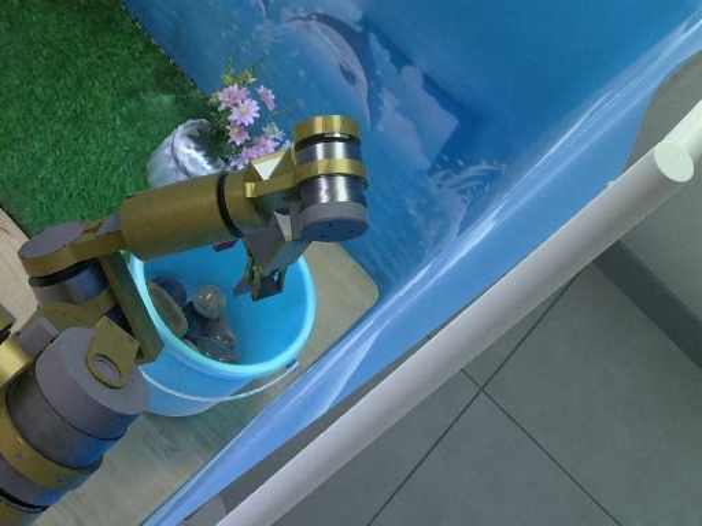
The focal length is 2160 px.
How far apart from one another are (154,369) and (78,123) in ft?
1.222

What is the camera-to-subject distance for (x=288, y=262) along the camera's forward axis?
7.206ft

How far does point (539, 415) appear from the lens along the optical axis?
3.674 m

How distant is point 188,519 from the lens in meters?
3.251

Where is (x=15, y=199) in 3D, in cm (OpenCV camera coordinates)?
(-38.4, -7.3, 247.2)

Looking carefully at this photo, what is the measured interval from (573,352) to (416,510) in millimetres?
483

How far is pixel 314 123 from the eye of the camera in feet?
6.477

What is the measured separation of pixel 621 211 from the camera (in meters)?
1.137

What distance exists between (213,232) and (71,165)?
563 mm

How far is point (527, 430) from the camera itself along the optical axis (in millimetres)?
3646

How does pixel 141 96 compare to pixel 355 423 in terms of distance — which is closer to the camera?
pixel 355 423

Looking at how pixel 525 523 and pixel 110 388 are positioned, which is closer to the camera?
pixel 110 388

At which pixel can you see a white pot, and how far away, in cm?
(189,156), 255.3 cm

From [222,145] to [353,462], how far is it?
103.4 cm

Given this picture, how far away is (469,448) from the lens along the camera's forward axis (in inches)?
140.67

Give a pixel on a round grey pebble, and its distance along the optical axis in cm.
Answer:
(210,302), 247.3 cm

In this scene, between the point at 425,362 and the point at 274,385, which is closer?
the point at 425,362

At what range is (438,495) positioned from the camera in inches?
137.82

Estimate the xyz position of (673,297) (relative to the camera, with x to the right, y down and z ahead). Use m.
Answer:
(0.573, 0.062, 3.833)
